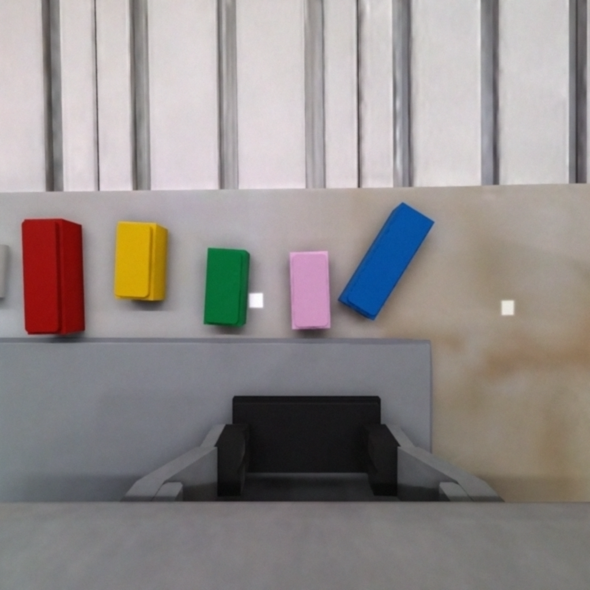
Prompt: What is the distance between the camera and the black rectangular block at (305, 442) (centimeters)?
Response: 9.9

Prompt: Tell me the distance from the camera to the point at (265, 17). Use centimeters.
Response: 10.5

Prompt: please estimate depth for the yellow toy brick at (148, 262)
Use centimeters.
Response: 9.5

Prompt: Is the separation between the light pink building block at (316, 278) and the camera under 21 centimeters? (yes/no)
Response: yes

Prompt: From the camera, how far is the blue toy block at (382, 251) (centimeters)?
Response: 9.4

